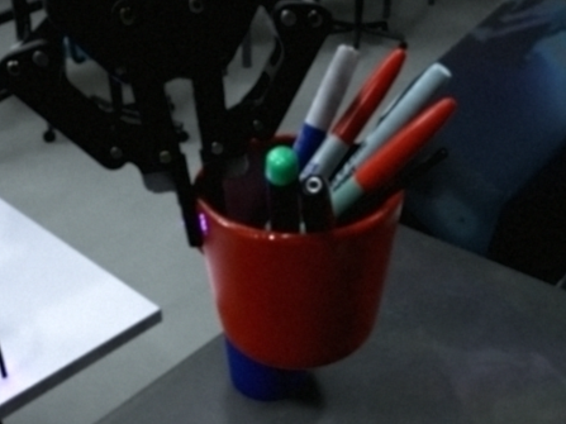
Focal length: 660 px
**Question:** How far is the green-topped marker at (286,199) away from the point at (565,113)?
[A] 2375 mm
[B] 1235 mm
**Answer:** [B] 1235 mm

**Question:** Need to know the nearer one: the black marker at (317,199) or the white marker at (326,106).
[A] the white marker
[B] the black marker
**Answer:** [B] the black marker

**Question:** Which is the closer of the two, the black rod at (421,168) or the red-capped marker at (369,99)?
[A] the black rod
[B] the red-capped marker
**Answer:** [A] the black rod

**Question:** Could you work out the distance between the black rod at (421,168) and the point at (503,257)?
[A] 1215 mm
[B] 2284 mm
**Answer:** [A] 1215 mm

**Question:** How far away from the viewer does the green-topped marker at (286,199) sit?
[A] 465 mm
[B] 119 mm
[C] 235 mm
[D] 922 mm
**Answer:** [C] 235 mm

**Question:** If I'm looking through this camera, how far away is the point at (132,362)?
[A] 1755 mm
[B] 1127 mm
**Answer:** [A] 1755 mm

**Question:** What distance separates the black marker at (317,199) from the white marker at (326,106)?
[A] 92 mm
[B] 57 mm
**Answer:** [A] 92 mm

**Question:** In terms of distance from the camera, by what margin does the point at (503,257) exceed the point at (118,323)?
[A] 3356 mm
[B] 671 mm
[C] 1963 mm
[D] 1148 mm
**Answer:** [B] 671 mm

